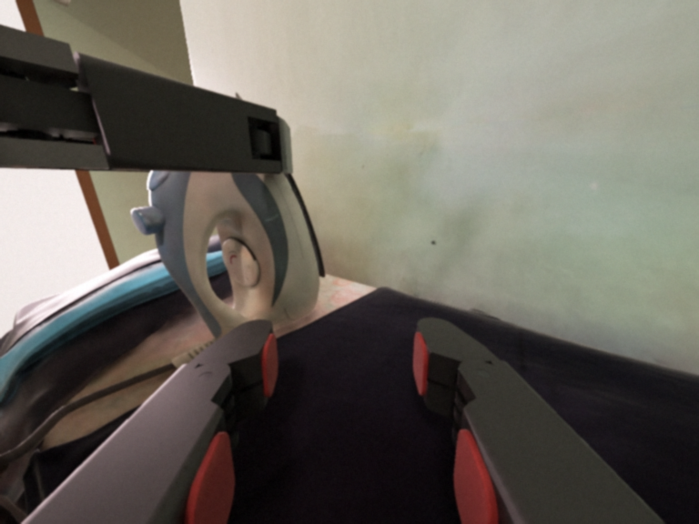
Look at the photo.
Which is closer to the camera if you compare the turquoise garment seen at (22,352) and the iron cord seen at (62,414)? the iron cord
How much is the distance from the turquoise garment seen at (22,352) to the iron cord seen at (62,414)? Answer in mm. around 126 millimeters
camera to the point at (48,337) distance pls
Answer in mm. around 222 millimeters
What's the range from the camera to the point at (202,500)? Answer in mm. around 68 millimeters
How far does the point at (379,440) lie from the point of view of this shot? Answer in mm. around 160 millimeters
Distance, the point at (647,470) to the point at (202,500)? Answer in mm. around 252 millimeters
